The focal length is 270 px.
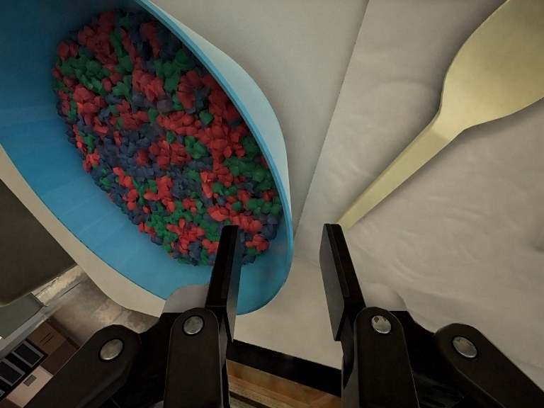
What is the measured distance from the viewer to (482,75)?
3.86 inches

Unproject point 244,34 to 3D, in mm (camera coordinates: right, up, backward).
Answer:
(-13, 82, -128)

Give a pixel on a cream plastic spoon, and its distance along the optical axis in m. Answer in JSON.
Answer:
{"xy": [488, 81], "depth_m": 0.098}

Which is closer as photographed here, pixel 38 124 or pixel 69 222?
pixel 38 124

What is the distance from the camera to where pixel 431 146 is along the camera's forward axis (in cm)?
11.1

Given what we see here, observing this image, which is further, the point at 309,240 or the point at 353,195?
the point at 309,240

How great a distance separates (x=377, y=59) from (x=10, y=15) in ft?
0.486

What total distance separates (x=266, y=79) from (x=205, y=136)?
0.045 metres

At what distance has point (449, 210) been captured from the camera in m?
0.134

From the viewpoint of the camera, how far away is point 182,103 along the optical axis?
113 millimetres

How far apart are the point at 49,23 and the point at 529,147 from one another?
0.674 feet

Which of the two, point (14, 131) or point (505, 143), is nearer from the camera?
point (505, 143)

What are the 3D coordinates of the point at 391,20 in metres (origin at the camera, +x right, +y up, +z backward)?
(0.045, 0.070, -0.101)

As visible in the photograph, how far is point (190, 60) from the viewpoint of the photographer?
0.097m

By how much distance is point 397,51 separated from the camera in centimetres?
10.6

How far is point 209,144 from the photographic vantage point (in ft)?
0.412

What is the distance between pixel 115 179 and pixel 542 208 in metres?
0.229

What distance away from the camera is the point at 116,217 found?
0.195 m
